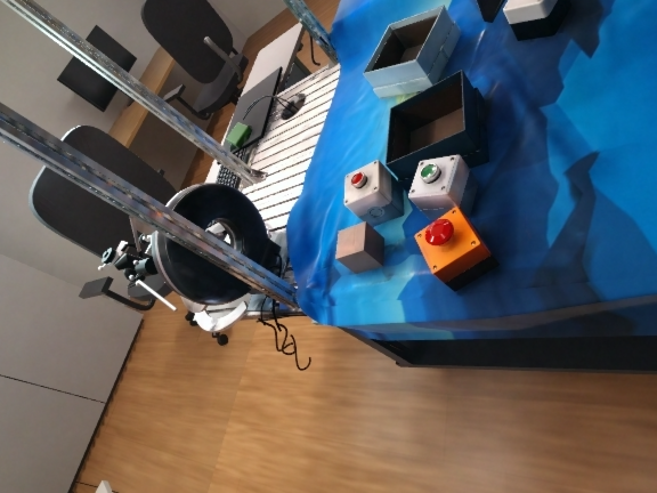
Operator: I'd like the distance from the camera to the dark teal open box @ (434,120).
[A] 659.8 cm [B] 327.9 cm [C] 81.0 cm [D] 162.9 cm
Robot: C
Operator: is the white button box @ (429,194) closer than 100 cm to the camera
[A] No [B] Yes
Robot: B
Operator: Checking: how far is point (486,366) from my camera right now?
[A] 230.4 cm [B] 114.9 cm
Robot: B
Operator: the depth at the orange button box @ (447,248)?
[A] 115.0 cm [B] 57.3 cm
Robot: B
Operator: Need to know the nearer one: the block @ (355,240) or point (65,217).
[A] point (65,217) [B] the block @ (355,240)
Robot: B
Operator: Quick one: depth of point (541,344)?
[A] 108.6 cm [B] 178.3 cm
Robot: A
